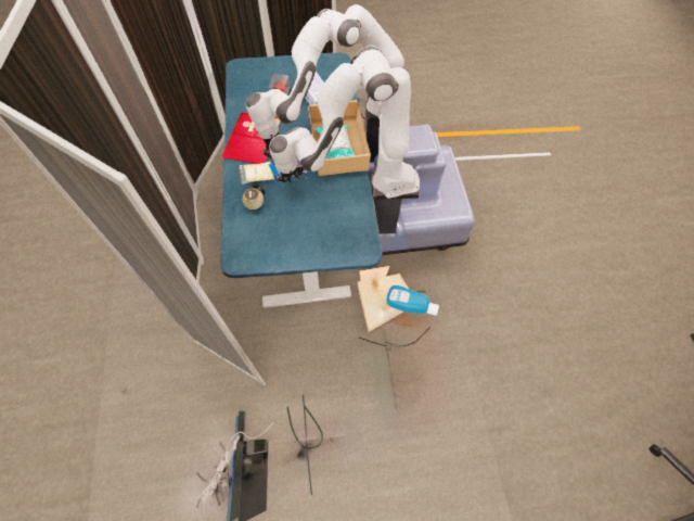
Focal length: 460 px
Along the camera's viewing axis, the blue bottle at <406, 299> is 258cm out.
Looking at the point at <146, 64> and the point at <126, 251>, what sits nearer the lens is the point at <126, 251>.
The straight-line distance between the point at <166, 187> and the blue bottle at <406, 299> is 139cm.
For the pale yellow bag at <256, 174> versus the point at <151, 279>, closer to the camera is the point at <151, 279>.
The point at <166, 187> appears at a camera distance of 232cm.
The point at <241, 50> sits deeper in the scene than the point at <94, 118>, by 139cm.
